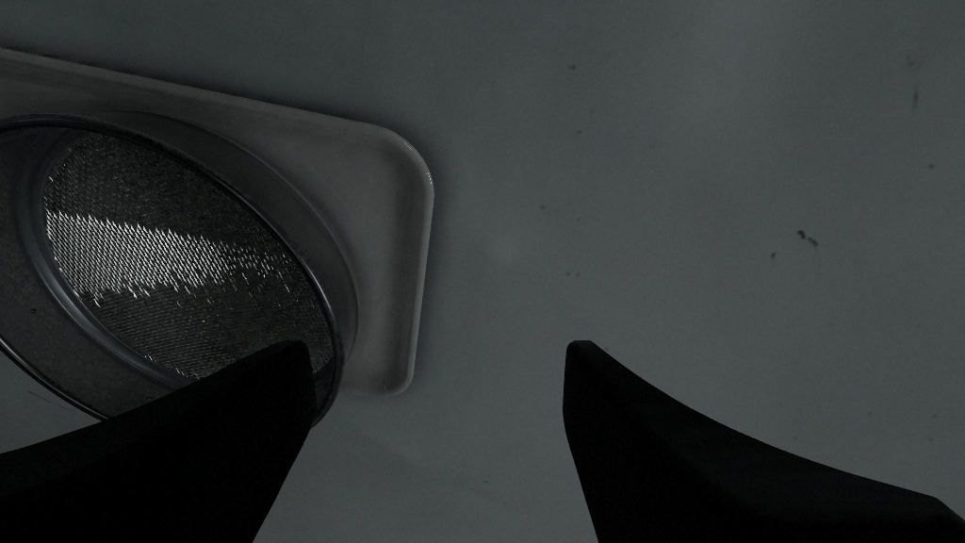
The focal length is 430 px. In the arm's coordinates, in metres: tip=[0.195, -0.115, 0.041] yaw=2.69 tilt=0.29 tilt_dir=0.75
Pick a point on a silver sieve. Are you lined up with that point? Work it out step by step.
Silver sieve: pixel (66, 346)
Going straight down, the gripper lands at: (488, 180)
Gap right in the picture ≈ -0.263 m
Gap up in the picture ≈ -0.106 m
Picture right, in the arm's axes = (cos(yaw), sin(yaw)) = (cos(2.69), sin(2.69)) = (-0.900, 0.436)
Picture up, in the arm's axes = (-sin(yaw), cos(yaw)) = (-0.436, -0.900)
Move = gap right × picture right + gap up × picture up = -0.263 × (-0.900, 0.436) + (-0.106) × (-0.436, -0.900) = (0.283, -0.019) m
New position = tip + move = (0.195, -0.115) + (0.283, -0.019) = (0.478, -0.134) m
Distance to move = √(0.283² + (-0.019)²) = 0.284 m
Lined up (within 0.02 m)? 0.284 ≥ 0.02, so no
